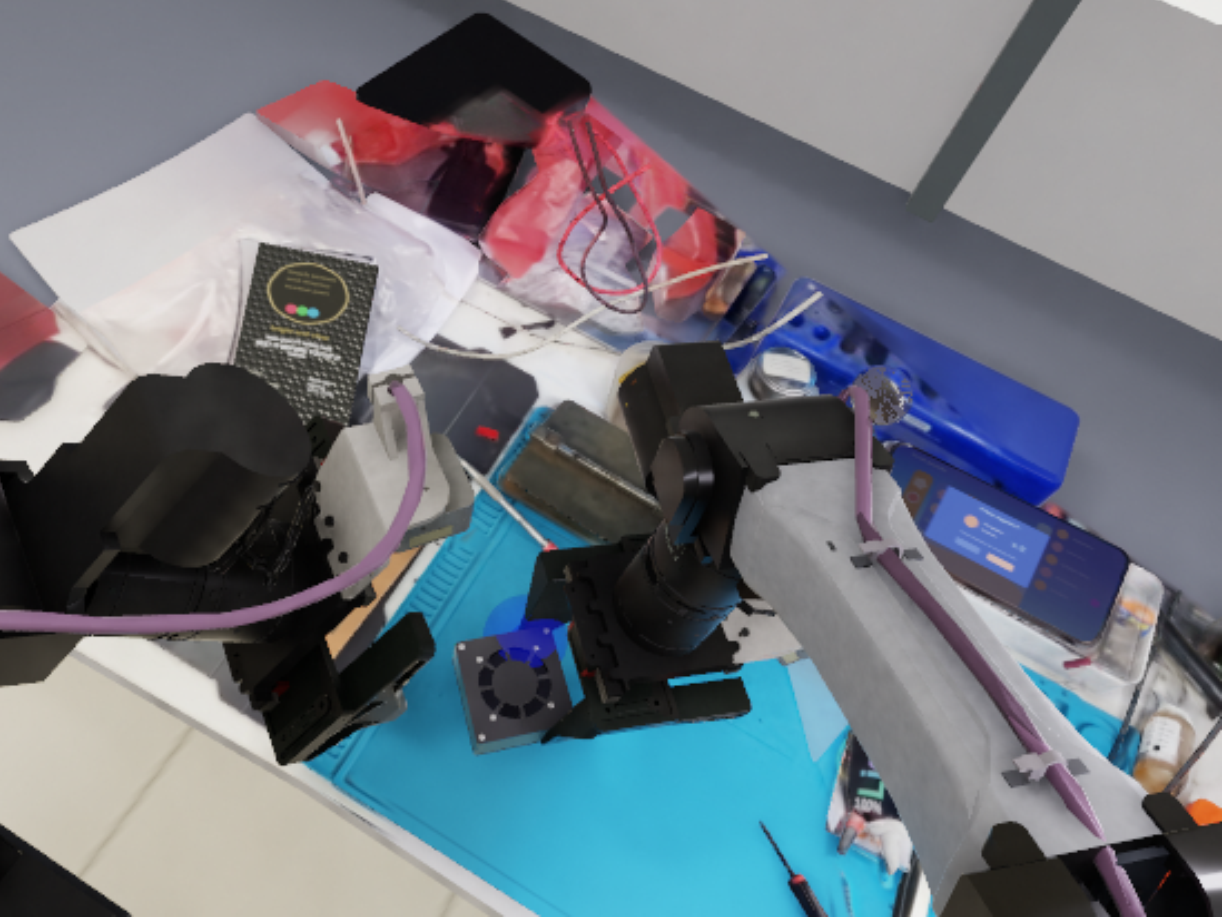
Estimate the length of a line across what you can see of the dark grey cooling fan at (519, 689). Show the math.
Real span: about 8.5 cm
Edge pixels: (500, 603), (531, 743)
Span in the image = sqrt((531 - 500)^2 + (743 - 603)^2) = 143 px
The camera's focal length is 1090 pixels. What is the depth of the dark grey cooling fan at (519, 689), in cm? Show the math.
Depth = focal length * real span / span in the image = 1090 * 8.5 / 143 = 64.8 cm
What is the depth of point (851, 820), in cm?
69.9
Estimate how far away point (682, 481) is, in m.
0.474
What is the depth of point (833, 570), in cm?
40.6
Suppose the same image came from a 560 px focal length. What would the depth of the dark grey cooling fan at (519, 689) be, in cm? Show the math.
Depth = focal length * real span / span in the image = 560 * 8.5 / 143 = 33.3 cm
